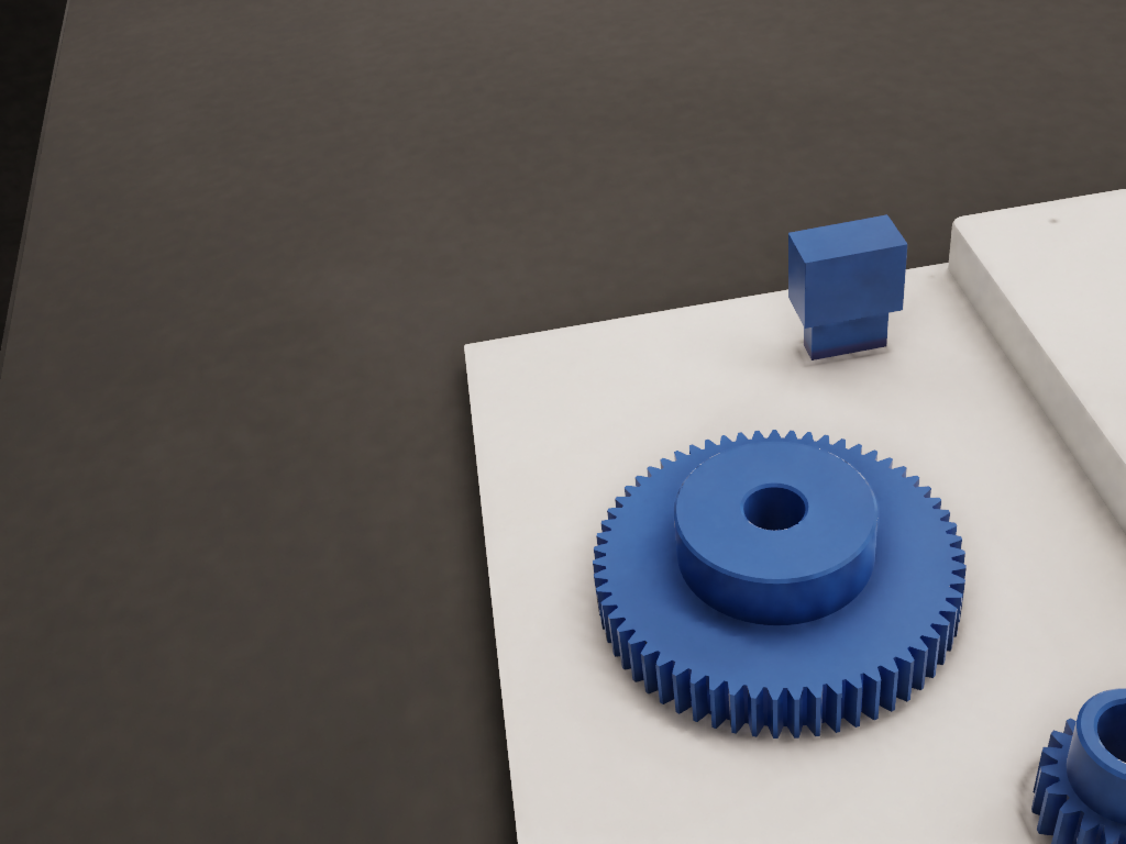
**Give me the width of the large blue gear @ (781, 526), please.**
6.1 cm

**How far should the jaws open to grab the blue block @ (831, 268)?**
2.4 cm

**Which is at a greater distance from the camera, the large blue gear @ (781, 526) or the blue block @ (831, 268)?**
the blue block

